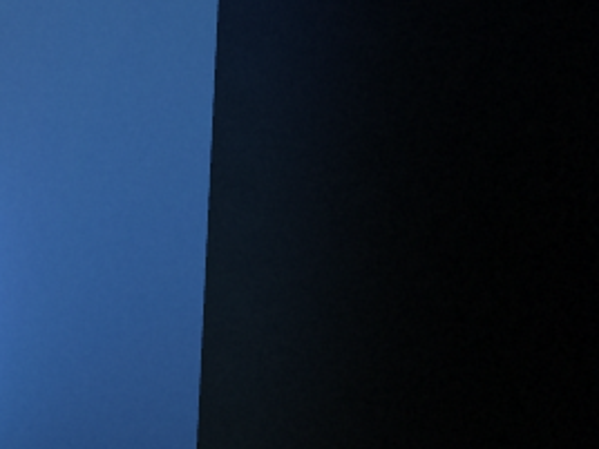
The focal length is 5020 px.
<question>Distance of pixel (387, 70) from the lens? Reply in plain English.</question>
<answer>Estimated at 1.74 metres.</answer>
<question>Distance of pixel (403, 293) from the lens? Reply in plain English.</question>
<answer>Estimated at 1.75 metres.</answer>
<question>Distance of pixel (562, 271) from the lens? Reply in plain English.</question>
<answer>Estimated at 1.73 metres.</answer>
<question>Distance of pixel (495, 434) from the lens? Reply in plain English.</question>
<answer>Estimated at 1.75 metres.</answer>
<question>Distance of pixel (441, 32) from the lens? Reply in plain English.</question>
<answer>Estimated at 1.73 metres.</answer>
